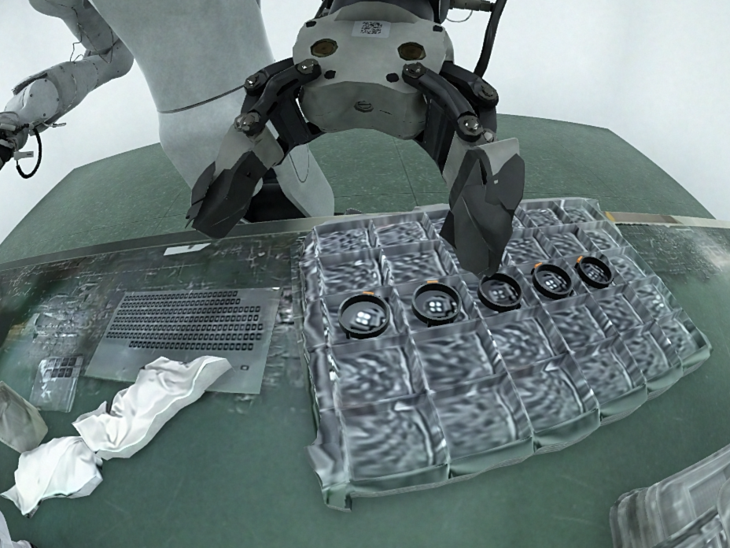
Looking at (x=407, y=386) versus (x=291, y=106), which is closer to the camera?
(x=291, y=106)

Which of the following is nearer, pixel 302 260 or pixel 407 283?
pixel 407 283

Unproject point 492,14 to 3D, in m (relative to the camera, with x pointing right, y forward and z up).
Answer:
(0.075, 0.143, 0.149)

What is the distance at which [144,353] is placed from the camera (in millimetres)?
301

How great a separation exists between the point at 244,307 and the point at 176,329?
82 millimetres

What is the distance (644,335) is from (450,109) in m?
0.34

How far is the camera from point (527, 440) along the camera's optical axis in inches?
8.11

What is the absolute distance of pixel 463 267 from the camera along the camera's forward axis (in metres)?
0.15

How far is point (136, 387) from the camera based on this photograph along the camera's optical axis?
0.26 m

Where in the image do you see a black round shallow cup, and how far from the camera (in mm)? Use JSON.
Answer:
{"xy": [594, 274], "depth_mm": 335}

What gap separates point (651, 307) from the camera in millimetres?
297

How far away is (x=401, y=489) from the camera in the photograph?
198mm

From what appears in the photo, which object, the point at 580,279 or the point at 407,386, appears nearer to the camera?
the point at 407,386

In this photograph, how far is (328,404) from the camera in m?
0.24

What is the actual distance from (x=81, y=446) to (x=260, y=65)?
543mm

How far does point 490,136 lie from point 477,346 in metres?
0.21

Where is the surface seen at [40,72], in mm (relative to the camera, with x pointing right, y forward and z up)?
(-552, 305, 355)

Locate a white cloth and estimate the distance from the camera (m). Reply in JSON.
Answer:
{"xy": [37, 477], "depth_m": 0.173}

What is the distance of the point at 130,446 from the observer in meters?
0.22
